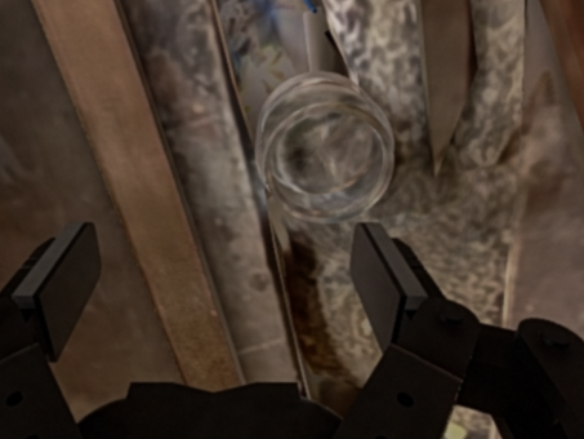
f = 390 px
how much farther the glass jar at (315, 96) is than the surface at (57, 319): 96mm
the scissors at (450, 35) depth (from camera): 219mm
the long wooden strip at (96, 81) distance from viewpoint: 206mm
the surface at (177, 285)/the surface at (161, 100) farther from lens: the surface at (177, 285)
closest to lens, the surface at (191, 422) or the surface at (508, 65): the surface at (191, 422)
viewer distance to the surface at (364, 283): 125mm
line length the long wooden strip at (96, 81) to the glass jar at (315, 96): 130mm
the surface at (560, 185) camera range: 292mm
